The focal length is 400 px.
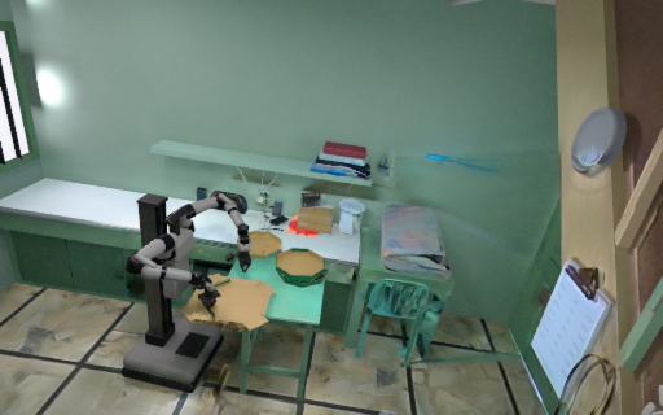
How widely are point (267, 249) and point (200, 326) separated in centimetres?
71.7

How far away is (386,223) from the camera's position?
9.469 ft

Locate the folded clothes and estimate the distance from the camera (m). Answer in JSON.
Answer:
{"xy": [354, 156], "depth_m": 2.864}

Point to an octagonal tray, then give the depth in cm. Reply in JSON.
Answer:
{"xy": [307, 266], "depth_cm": 263.4}

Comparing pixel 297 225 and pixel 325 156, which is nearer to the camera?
pixel 325 156

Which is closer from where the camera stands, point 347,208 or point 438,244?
point 438,244

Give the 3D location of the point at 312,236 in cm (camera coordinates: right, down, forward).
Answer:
(-14.4, 22.4, 305.1)

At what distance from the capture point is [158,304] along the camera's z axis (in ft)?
8.11

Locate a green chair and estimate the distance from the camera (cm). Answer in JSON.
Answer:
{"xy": [403, 297], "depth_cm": 271.6}

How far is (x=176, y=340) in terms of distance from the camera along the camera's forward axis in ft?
8.71

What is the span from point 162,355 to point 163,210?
0.97 meters

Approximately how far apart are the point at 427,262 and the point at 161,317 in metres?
1.76

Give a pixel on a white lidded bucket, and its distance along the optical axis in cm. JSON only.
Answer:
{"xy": [352, 221], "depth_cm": 309.0}

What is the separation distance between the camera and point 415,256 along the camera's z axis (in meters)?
2.65

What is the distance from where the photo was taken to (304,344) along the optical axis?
2379mm

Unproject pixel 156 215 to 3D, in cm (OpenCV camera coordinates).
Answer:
(-97.8, 4.7, 221.3)

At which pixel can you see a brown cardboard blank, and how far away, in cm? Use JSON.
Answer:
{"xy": [250, 301], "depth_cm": 227.2}

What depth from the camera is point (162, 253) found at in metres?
2.13

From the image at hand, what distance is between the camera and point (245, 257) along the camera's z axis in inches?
93.02

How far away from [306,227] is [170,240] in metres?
1.21

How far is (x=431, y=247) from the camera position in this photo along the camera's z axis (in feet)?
8.66

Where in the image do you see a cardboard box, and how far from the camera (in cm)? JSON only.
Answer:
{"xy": [323, 217], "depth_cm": 305.5}

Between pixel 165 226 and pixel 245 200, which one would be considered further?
pixel 245 200
